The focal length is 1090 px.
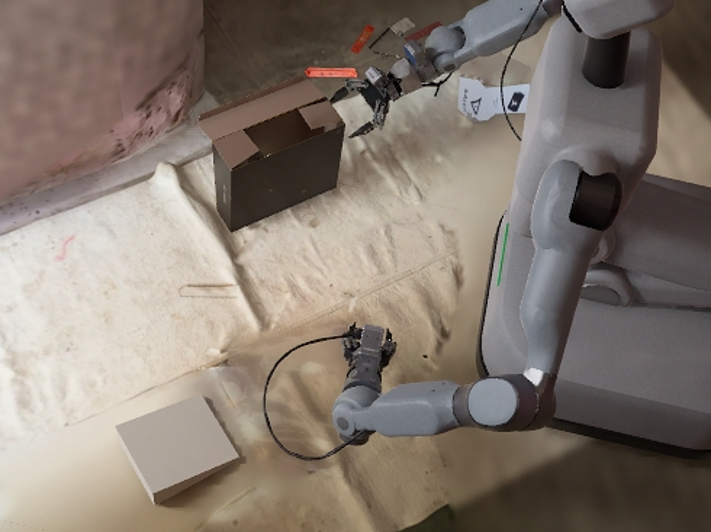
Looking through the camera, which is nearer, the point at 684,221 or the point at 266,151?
the point at 684,221

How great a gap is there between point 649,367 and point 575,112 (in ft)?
2.074

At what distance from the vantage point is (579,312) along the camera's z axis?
2.183 metres

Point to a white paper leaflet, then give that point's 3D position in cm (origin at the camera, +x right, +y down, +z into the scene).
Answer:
[485,99], at (33.3, -42.8, 279.0)

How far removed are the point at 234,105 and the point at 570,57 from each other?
34.21 inches

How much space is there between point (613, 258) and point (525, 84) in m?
0.868

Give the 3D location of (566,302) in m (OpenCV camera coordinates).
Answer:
(0.334, 0.057, 1.725)

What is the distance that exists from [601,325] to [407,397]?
1.664 feet

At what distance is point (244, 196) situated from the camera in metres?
2.409

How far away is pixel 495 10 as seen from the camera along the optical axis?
2.357 meters

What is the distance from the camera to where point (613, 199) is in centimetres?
170.3

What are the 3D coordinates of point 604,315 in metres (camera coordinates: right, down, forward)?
(0.499, 0.099, 2.185)

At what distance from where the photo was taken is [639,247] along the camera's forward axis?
6.731 ft

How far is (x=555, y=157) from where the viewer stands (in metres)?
1.768

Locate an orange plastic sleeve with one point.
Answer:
(343, 70)

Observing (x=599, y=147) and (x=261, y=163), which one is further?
(x=261, y=163)

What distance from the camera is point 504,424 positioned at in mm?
1723

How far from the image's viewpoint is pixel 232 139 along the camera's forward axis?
92.18 inches

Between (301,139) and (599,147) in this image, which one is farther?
(301,139)

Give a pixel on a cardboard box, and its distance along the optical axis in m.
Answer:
[254, 119], 2.381 m
